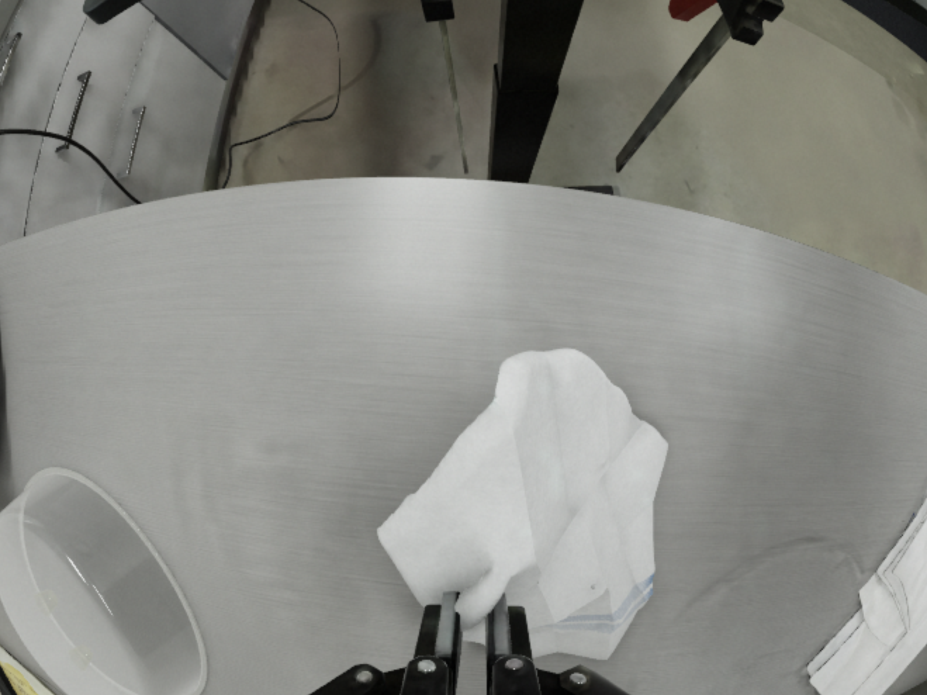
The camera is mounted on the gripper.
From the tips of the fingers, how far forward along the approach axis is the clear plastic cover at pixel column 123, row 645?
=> About 3.3 cm.
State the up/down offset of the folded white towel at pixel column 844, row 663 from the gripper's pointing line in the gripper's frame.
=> 19.1 cm down in the tool frame.
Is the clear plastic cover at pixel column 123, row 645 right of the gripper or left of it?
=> For the clear plastic cover at pixel column 123, row 645, it's left.
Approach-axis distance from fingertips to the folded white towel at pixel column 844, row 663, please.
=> Around 8.3 cm forward.
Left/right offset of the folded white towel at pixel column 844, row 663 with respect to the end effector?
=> 36.4 cm to the right, roughly.
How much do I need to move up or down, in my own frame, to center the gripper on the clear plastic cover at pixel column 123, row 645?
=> Jog 9.5 cm down.
